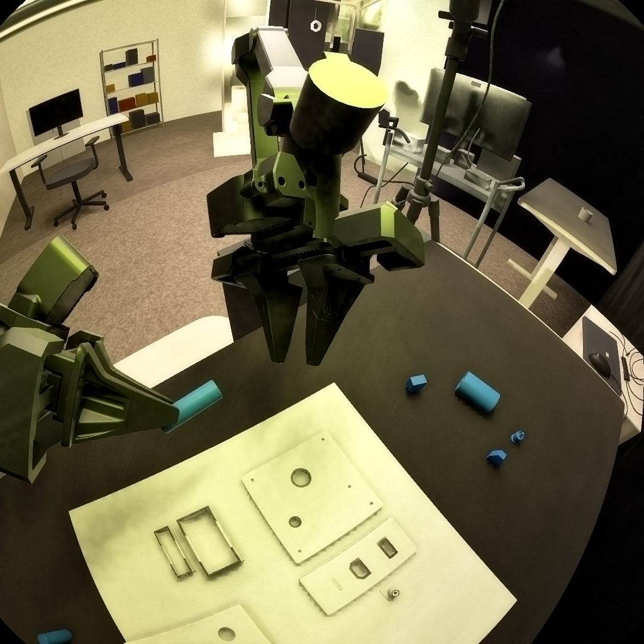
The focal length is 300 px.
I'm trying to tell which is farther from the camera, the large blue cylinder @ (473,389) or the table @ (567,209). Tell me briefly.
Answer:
The table, I'd say.
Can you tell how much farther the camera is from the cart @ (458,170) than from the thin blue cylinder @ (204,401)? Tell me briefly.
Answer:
The cart @ (458,170) sits 953 mm further back.
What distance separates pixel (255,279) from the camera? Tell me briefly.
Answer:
The depth is 232 mm.
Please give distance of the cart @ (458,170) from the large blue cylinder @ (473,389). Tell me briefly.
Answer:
Roughly 1171 mm in a straight line.
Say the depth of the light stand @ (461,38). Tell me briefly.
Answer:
314 mm from the camera.
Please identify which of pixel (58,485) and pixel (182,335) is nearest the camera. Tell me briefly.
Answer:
Closer: pixel (58,485)
